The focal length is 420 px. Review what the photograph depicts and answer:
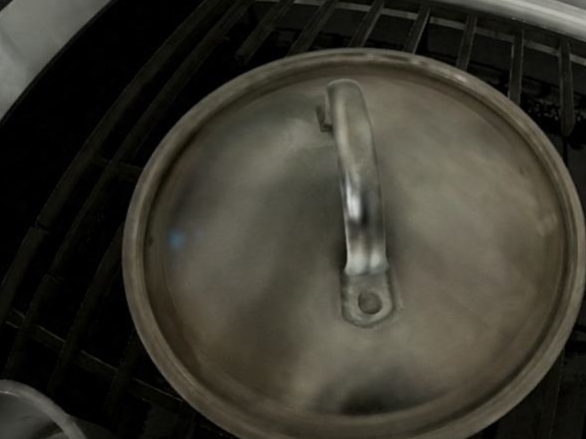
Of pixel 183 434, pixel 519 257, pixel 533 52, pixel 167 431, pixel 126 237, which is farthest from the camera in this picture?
pixel 533 52

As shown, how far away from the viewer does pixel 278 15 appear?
0.420 metres

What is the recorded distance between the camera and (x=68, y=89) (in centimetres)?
35.4

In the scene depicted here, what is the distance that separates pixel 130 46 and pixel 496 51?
1.312 ft

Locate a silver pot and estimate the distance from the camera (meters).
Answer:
[302, 68], 0.212 meters

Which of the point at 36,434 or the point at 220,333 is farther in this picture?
the point at 36,434

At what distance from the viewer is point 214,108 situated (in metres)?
0.204

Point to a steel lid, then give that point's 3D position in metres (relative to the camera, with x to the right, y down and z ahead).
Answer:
(346, 331), at (0.017, 0.037, 0.135)

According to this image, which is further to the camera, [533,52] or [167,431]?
[533,52]

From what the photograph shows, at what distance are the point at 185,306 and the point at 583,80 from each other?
18.22 inches

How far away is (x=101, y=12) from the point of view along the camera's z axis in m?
0.333

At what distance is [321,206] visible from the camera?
0.501ft

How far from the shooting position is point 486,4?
0.448 m

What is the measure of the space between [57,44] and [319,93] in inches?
10.06

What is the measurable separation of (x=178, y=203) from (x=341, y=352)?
9.5 cm

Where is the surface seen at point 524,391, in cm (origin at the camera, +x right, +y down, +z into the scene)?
(7.5, 5.6, 11.5)

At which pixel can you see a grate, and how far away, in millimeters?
(112, 415), 229 millimeters

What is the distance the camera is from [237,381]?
139 mm

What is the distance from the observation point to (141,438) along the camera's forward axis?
0.931 feet

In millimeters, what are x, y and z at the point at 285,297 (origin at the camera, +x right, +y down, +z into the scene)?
(-3, 27, 143)
